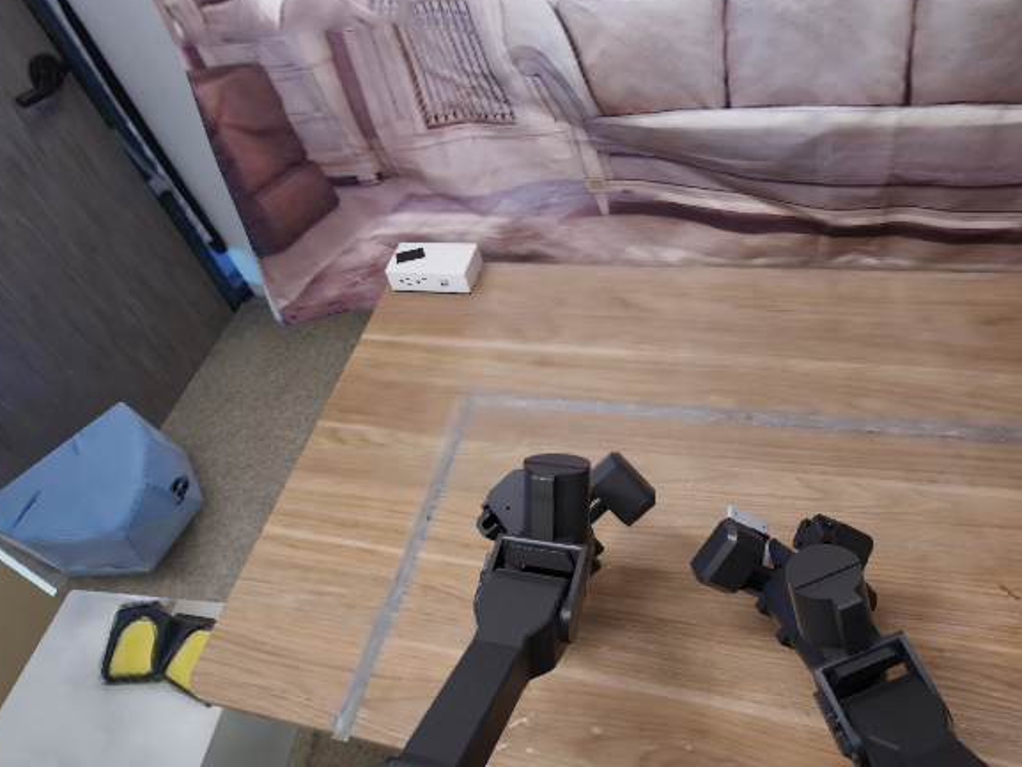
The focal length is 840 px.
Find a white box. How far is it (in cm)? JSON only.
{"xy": [404, 273], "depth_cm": 133.2}
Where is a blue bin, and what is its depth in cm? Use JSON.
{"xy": [126, 475], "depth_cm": 181.8}
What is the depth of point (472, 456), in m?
1.118
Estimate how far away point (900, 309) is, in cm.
111.7
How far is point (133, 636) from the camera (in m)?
1.614
